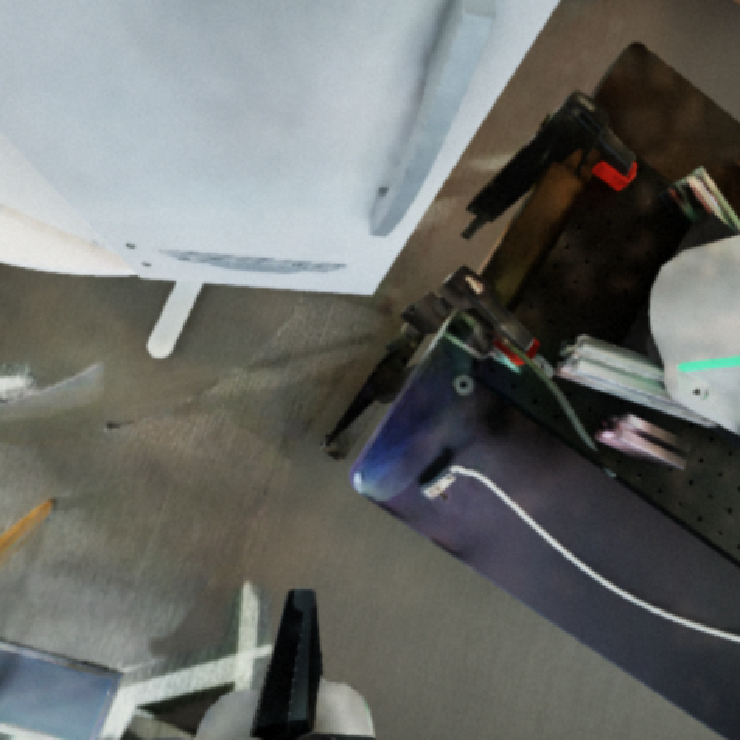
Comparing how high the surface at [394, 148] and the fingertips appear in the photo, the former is higher.
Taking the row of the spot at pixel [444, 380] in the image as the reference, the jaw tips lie below it.
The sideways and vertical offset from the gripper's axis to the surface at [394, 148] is 1.8 in right and 7.3 in up.
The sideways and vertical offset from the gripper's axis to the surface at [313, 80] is 0.1 in right and 7.8 in up.
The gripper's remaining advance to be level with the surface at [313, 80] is 3.6 in.
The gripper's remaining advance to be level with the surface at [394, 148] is 4.8 in.
